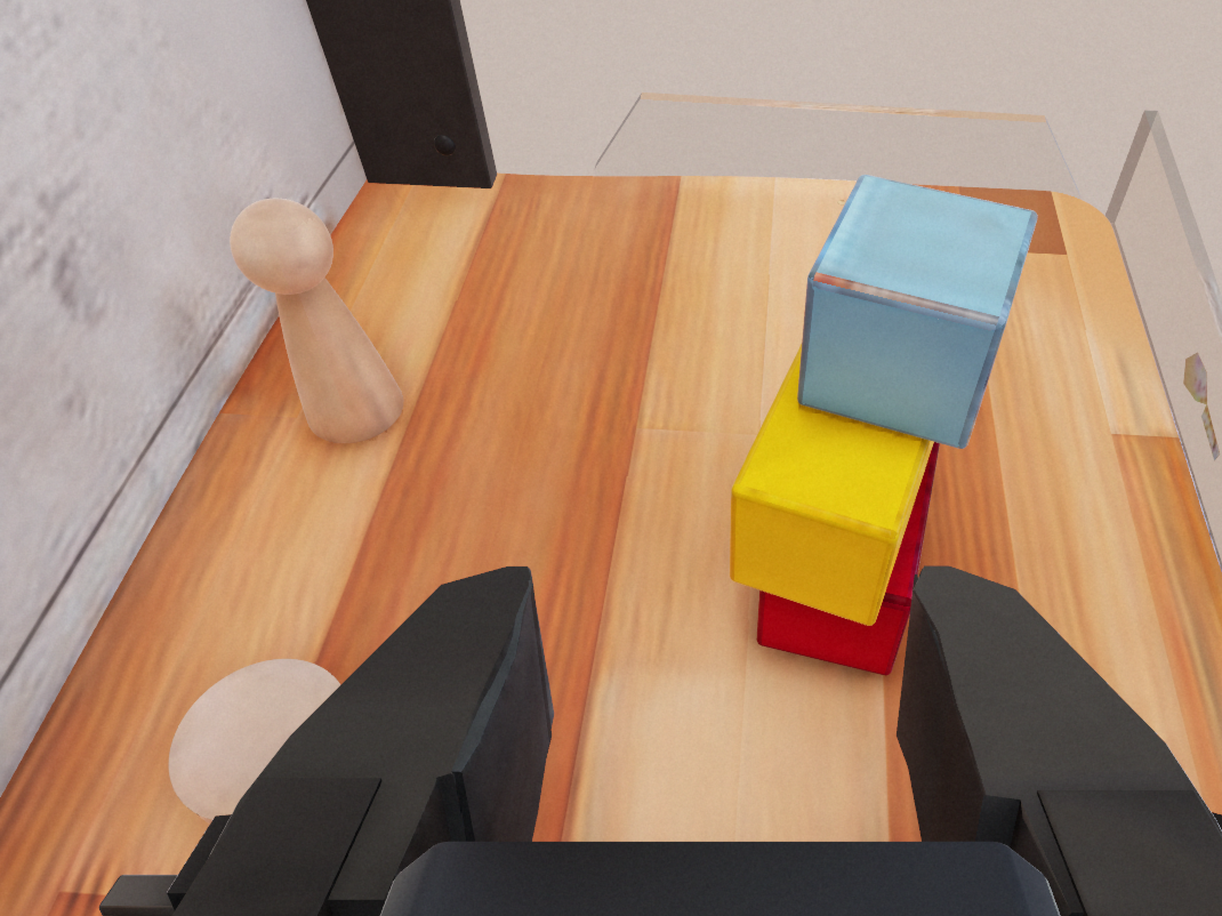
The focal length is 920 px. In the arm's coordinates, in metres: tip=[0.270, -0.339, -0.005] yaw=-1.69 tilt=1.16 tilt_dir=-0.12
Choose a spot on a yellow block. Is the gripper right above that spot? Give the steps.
Yellow block: at (802, 524)
Where the gripper would land: (724, 842)
Offset right in the picture ≈ 0.012 m
Offset up in the picture ≈ 0.034 m
Picture right, in the arm's axes = (cos(yaw), sin(yaw)) = (cos(-1.69), sin(-1.69)) = (-0.119, -0.993)
Picture up, in the arm's axes = (-sin(yaw), cos(yaw)) = (0.993, -0.119)
Move = offset right · picture right + offset up · picture up = 0.012 · (-0.119, -0.993) + 0.034 · (0.993, -0.119) = (0.032, -0.016) m
Target = tip + move = (0.270, -0.339) + (0.032, -0.016) = (0.302, -0.355) m
Length of the move = √(0.032² + (-0.016)²) = 0.036 m
Lined up (within 0.02 m)? 0.036 ≥ 0.02, so no
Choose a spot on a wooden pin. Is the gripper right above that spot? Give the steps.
Wooden pin: at (348, 391)
Where the gripper would land: (724, 842)
Offset right in the picture ≈ -0.092 m
Offset up in the picture ≈ 0.102 m
Picture right, in the arm's axes = (cos(yaw), sin(yaw)) = (cos(-1.69), sin(-1.69)) = (-0.119, -0.993)
Picture up, in the arm's axes = (-sin(yaw), cos(yaw)) = (0.993, -0.119)
Move = offset right · picture right + offset up · picture up = -0.092 · (-0.119, -0.993) + 0.102 · (0.993, -0.119) = (0.112, 0.079) m
Target = tip + move = (0.270, -0.339) + (0.112, 0.079) = (0.382, -0.260) m
Length of the move = √(0.112² + 0.079²) = 0.137 m
Lined up (within 0.02 m)? 0.137 ≥ 0.02, so no
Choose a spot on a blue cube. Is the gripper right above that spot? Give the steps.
Blue cube: at (937, 310)
Where the gripper would land: (724, 842)
Offset right in the picture ≈ 0.030 m
Offset up in the picture ≈ 0.049 m
Picture right, in the arm's axes = (cos(yaw), sin(yaw)) = (cos(-1.69), sin(-1.69)) = (-0.119, -0.993)
Picture up, in the arm's axes = (-sin(yaw), cos(yaw)) = (0.993, -0.119)
Move = offset right · picture right + offset up · picture up = 0.030 · (-0.119, -0.993) + 0.049 · (0.993, -0.119) = (0.045, -0.036) m
Target = tip + move = (0.270, -0.339) + (0.045, -0.036) = (0.315, -0.375) m
Length of the move = √(0.045² + (-0.036)²) = 0.058 m
Lined up (within 0.02 m)? 0.058 ≥ 0.02, so no
